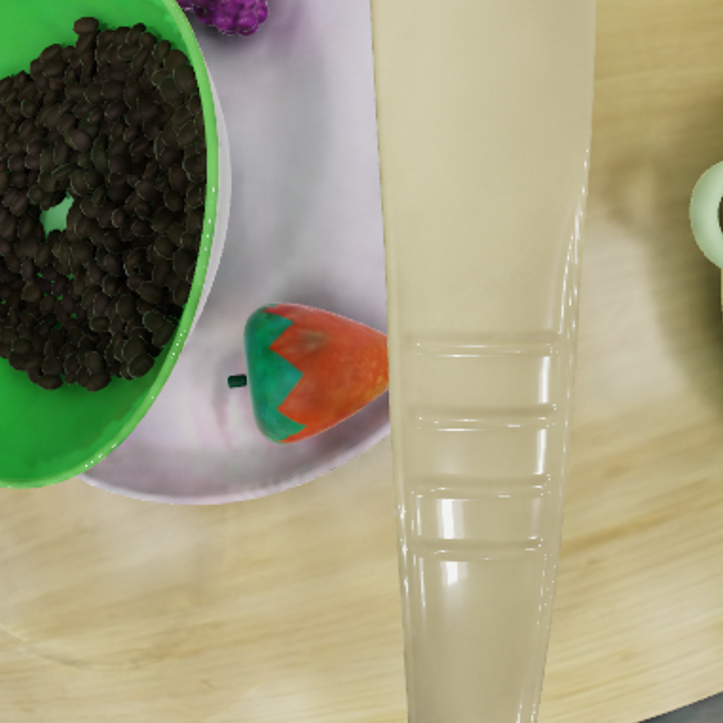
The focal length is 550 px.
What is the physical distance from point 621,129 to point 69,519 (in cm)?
27.9

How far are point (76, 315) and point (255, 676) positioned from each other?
18.7 cm

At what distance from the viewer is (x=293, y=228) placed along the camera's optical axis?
181 millimetres

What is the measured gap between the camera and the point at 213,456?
0.203 meters

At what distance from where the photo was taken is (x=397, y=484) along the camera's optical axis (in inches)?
2.41

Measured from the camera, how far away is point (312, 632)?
225 mm

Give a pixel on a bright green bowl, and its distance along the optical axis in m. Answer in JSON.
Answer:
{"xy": [35, 147], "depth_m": 0.164}

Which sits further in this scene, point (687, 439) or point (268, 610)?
point (268, 610)

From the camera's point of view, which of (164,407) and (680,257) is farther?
(164,407)

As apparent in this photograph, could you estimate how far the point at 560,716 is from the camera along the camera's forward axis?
22.2 cm

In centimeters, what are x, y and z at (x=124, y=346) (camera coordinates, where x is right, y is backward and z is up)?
(-7.6, -16.5, 0.7)

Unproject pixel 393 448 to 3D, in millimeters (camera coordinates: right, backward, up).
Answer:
(4, -61, -10)

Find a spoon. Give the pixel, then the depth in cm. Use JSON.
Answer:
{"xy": [467, 420], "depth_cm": 5.7}

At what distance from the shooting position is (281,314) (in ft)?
0.523

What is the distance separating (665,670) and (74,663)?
329 mm

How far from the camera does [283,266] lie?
18.4 centimetres

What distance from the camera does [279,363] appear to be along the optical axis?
0.149 m

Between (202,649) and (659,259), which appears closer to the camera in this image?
(659,259)

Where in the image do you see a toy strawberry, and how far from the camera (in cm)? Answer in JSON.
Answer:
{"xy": [312, 374], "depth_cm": 15.1}

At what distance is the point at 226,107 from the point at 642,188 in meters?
0.144
